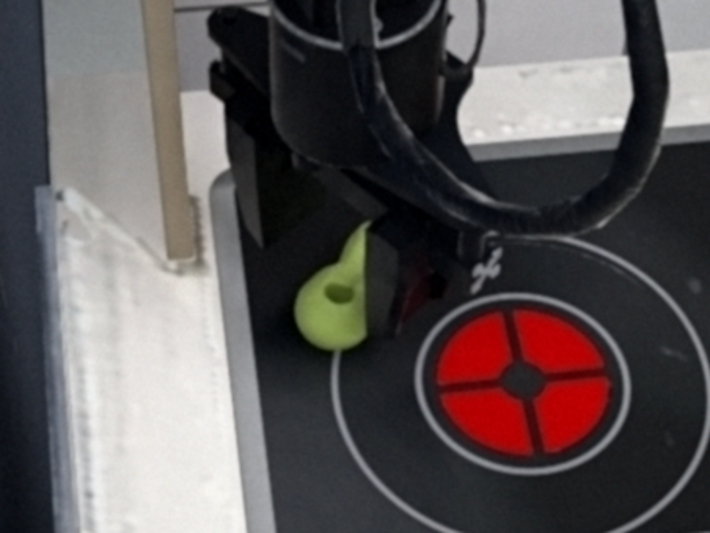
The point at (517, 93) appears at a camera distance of 60 cm.
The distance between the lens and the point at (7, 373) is 66 cm.
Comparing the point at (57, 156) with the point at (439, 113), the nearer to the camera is the point at (439, 113).
